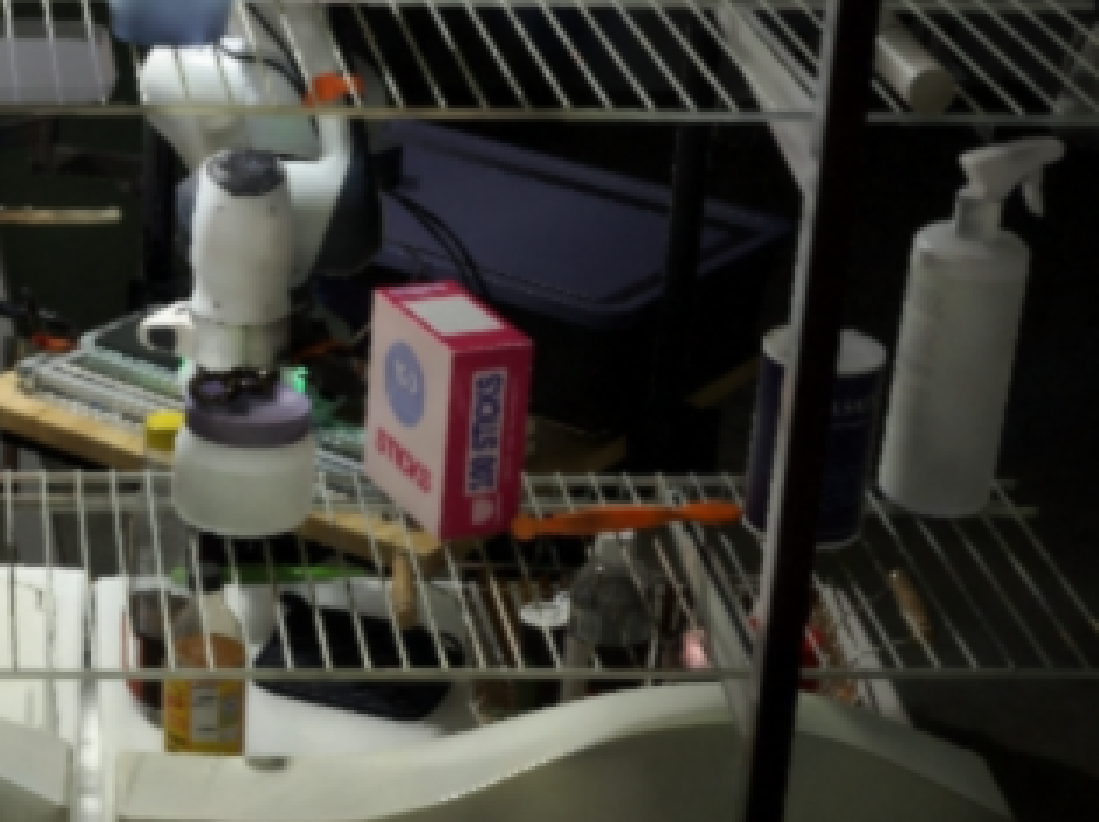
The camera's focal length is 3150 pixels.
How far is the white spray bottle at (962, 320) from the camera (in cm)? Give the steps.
Real size ≈ 27.4 cm
Endpoints: (921, 513), (1000, 143)
Size in pixels = √((1000 - 921)² + (513 - 143)²) = 378 px
Distance from the camera = focal length × real size / size in pixels = 3150 × 27.4 / 378 = 228.3 cm
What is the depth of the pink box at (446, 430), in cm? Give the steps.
Real size ≈ 18.7 cm
Endpoints: (439, 541), (456, 283)
Size in pixels = √((456 - 439)² + (541 - 283)²) = 259 px
Distance from the camera = focal length × real size / size in pixels = 3150 × 18.7 / 259 = 227.4 cm
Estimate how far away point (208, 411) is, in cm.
217.6
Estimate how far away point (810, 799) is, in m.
2.319
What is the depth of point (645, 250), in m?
3.473
